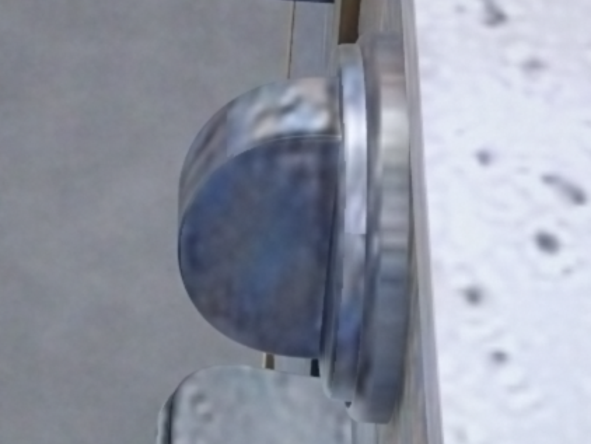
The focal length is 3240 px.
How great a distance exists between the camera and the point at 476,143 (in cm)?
38.4

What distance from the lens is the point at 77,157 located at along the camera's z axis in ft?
4.005

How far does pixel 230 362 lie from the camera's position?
115.6cm

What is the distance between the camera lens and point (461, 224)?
0.374m

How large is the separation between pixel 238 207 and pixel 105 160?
30.63 inches

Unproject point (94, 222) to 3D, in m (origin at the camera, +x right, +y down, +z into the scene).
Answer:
(-0.074, 0.000, 1.198)

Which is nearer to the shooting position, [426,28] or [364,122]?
[426,28]

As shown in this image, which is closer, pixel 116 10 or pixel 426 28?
pixel 426 28

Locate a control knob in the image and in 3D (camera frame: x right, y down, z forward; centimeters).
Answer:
(303, 282), at (0.1, 0.8, 45.7)

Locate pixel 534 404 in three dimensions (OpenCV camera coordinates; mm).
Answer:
(26, 20, 356)

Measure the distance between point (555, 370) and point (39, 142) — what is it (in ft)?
2.872

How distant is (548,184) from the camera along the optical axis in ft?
1.245

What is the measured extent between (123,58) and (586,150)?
88.3 centimetres

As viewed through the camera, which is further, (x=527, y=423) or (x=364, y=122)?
(x=364, y=122)

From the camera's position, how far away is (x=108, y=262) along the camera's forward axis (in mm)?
1185

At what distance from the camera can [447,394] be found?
35.7 centimetres

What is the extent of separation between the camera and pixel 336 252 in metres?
0.436
